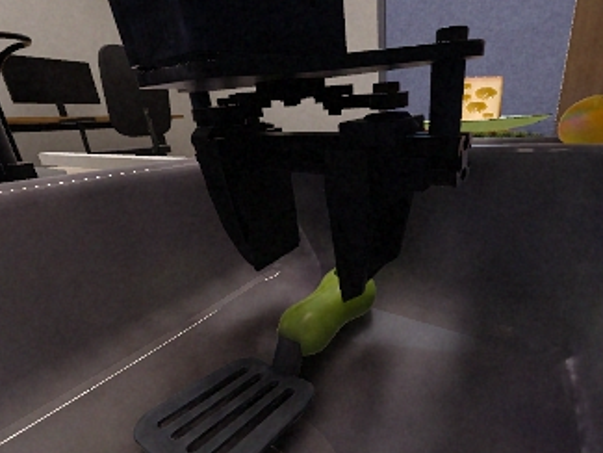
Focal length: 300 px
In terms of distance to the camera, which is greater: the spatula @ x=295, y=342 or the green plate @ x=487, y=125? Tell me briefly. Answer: The farther one is the green plate.
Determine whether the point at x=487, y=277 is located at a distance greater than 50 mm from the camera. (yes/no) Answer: yes
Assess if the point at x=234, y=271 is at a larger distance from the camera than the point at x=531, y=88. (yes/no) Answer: no
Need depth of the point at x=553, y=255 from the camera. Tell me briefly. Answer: Looks like 90 mm.
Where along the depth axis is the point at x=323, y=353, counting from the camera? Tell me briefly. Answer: That's 106 mm.
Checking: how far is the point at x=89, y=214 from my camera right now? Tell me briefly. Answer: 112 mm or so.
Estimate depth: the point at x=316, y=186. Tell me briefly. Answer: The depth is 149 mm.
